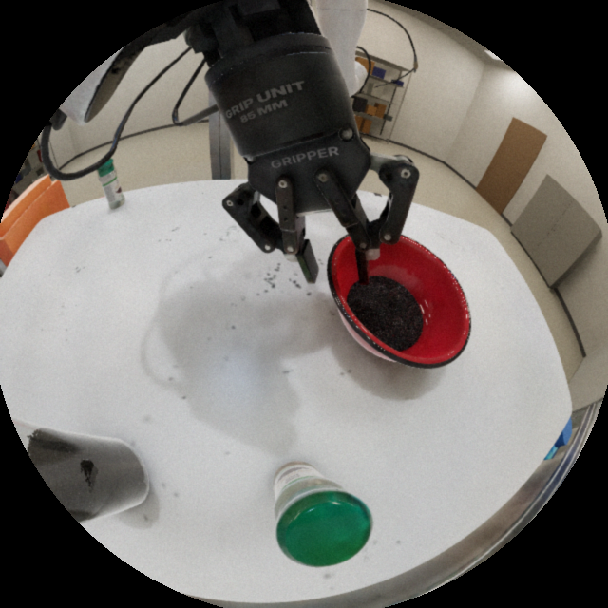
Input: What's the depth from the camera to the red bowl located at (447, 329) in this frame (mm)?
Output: 189
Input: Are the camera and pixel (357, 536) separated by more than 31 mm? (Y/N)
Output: Y
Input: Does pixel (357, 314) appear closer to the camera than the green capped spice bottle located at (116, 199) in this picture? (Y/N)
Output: Y
